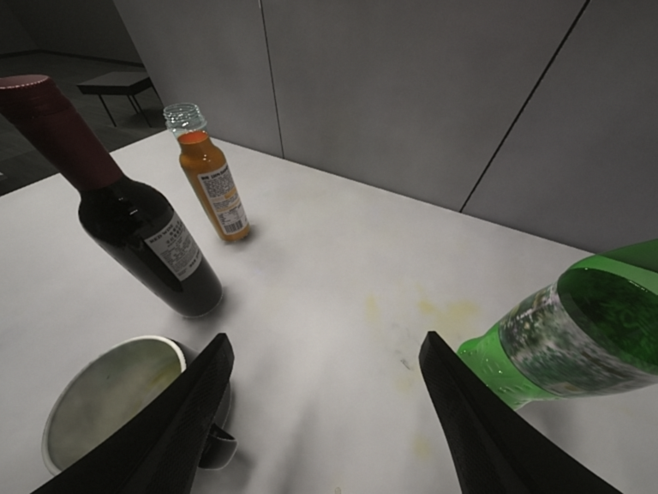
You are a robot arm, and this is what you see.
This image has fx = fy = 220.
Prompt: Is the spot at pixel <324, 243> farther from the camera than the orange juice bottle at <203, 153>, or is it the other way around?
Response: The spot at pixel <324, 243>.

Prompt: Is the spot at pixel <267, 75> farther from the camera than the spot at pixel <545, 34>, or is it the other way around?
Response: The spot at pixel <267, 75>.

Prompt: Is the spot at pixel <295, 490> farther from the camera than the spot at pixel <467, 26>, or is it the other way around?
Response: The spot at pixel <467, 26>.

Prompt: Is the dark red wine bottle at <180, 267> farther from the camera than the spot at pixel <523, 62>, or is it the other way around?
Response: The spot at pixel <523, 62>.

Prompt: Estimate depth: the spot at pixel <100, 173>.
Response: 153 millimeters.

